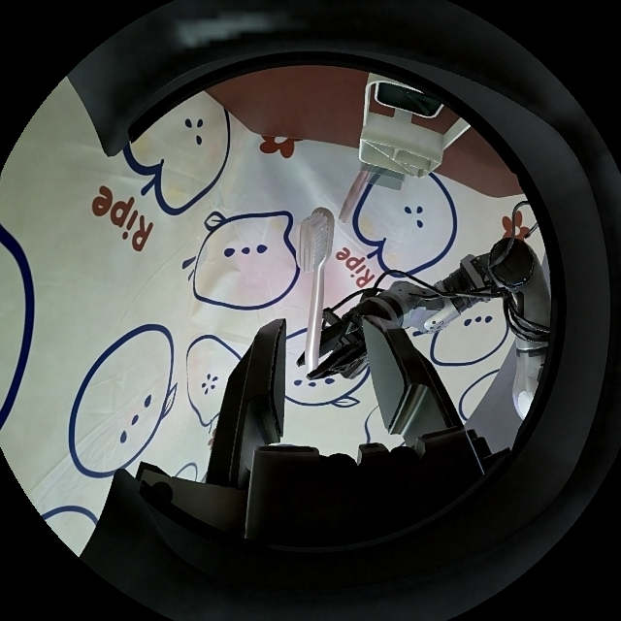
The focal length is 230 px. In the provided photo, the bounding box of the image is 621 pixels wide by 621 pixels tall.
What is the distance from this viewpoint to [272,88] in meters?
0.230

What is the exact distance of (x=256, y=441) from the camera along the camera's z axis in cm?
5.8

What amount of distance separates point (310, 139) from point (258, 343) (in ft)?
1.748

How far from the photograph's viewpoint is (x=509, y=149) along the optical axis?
0.029ft

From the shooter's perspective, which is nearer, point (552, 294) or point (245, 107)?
point (552, 294)

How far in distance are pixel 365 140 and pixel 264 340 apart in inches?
7.99

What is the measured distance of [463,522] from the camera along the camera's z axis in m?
0.009

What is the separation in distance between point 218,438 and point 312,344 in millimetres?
122

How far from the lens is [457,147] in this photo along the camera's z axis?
10.27 inches

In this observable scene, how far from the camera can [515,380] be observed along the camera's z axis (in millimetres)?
223

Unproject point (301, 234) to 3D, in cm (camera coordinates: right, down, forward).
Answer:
(-0.4, -3.1, 9.3)

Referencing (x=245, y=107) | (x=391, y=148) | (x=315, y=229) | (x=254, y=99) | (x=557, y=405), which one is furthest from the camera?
(x=245, y=107)

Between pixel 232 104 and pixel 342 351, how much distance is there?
1.455ft

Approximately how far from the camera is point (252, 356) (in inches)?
2.69

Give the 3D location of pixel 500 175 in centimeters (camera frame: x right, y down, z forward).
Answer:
(34.4, -24.5, 27.3)

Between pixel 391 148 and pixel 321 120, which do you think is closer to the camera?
pixel 391 148

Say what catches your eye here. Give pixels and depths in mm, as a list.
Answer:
- white toothbrush holder [406,140]: 163 mm

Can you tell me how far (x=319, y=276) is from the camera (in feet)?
0.391
